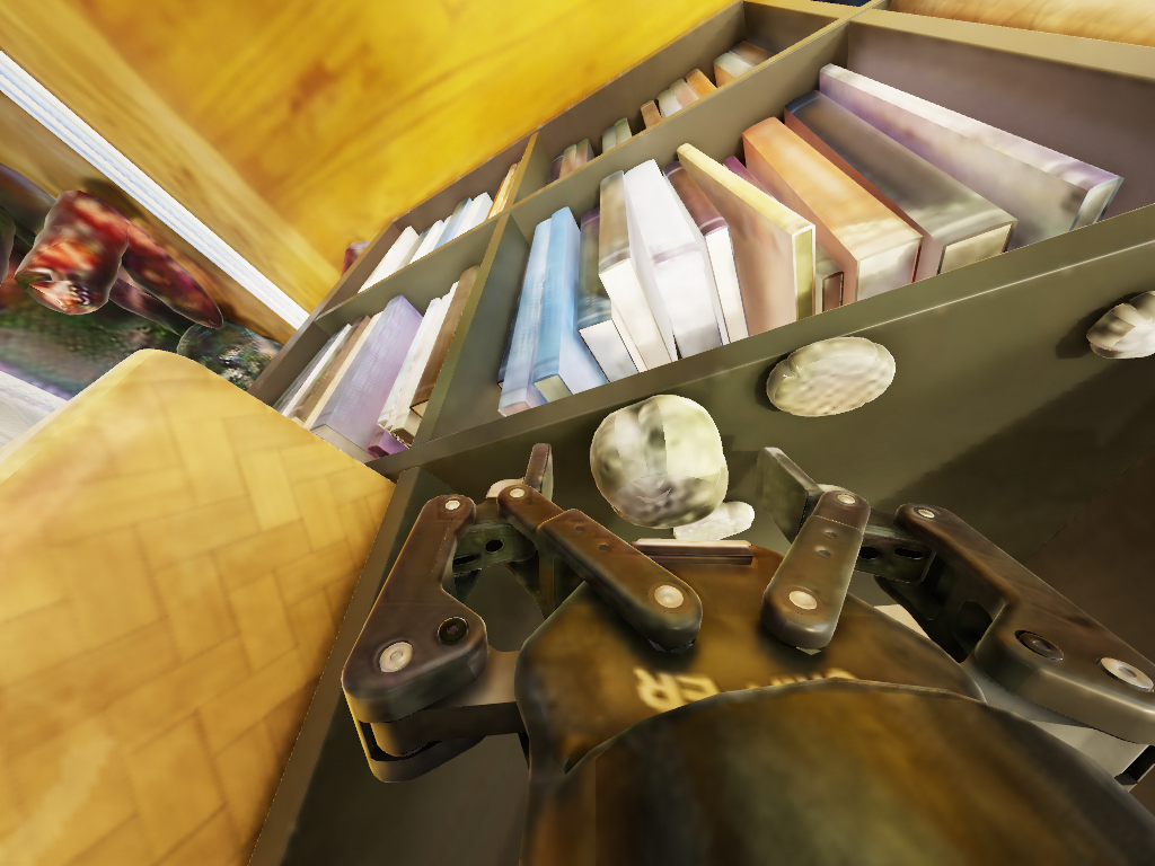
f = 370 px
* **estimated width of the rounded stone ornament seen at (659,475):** 2.1 in
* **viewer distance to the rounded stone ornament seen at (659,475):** 5.7 in
